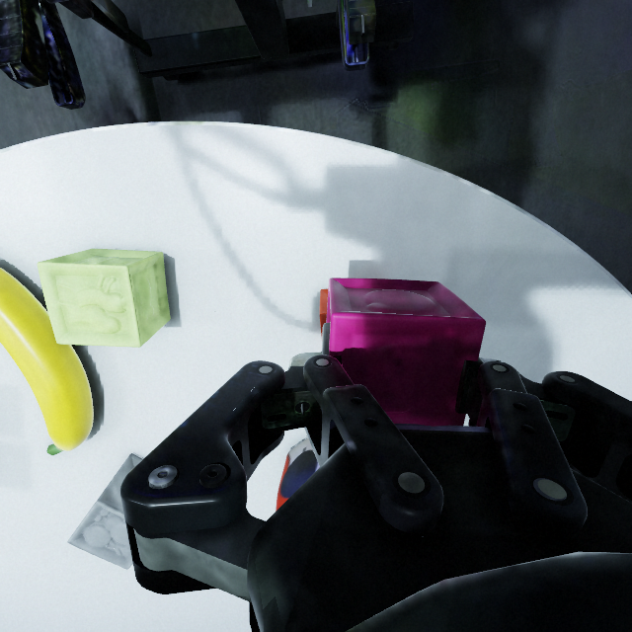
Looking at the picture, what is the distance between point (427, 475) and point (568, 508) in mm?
24

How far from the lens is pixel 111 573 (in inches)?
14.81

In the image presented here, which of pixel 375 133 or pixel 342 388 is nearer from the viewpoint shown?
pixel 342 388

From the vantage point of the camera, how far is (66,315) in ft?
0.730

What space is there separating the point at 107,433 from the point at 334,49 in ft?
2.735

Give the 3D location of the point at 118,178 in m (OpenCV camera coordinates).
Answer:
(-0.135, -0.095, 0.243)

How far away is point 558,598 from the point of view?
30mm

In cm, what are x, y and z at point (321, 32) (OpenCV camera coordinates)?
(1.1, -58.7, 73.2)

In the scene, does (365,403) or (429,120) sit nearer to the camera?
(365,403)

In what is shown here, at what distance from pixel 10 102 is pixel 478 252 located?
119.5 cm

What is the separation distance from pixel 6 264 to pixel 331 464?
1.011 feet

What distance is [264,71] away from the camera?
2.799ft

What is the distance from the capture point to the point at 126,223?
0.831 feet

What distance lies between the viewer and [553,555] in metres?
0.060

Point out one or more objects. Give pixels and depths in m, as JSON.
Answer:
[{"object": "light green block", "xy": [109, 297], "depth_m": 0.216}]

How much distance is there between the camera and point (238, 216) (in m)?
0.250

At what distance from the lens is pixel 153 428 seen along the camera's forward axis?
31.2cm

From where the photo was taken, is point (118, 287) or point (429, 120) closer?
point (118, 287)
